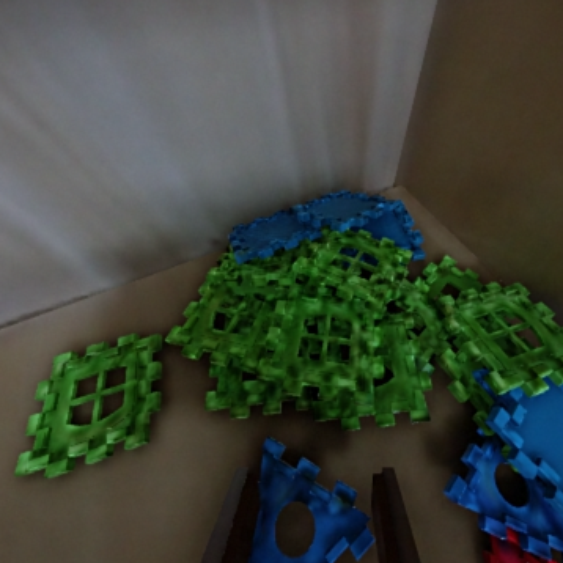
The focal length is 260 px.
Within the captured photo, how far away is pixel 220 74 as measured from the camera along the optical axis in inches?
4.56

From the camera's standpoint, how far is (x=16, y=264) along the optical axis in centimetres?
16.0

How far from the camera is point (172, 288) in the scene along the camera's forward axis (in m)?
0.17

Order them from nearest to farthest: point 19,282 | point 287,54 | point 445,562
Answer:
point 445,562, point 287,54, point 19,282

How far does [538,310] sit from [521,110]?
94 millimetres

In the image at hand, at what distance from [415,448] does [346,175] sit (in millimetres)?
166

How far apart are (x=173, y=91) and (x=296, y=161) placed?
0.227 ft

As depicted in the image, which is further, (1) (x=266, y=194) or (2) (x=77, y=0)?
(1) (x=266, y=194)

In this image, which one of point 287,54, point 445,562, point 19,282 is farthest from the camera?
point 19,282

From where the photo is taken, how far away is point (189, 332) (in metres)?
0.14

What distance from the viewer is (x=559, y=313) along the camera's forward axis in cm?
11.0

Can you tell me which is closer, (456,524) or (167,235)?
(456,524)

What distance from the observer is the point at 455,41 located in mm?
109

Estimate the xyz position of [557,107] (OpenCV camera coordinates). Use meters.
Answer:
(0.112, -0.071, 0.081)

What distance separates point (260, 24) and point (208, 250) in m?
0.13

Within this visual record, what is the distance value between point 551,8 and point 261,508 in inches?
8.13

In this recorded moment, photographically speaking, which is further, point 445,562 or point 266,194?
point 266,194

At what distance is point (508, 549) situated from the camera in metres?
0.08

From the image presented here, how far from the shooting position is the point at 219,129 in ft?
0.44

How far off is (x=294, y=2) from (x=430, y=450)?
0.20 meters

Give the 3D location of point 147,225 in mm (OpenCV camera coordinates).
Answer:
(-71, -33, 164)

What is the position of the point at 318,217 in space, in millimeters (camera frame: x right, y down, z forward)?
(25, -38, 145)

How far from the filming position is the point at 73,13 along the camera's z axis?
0.10m
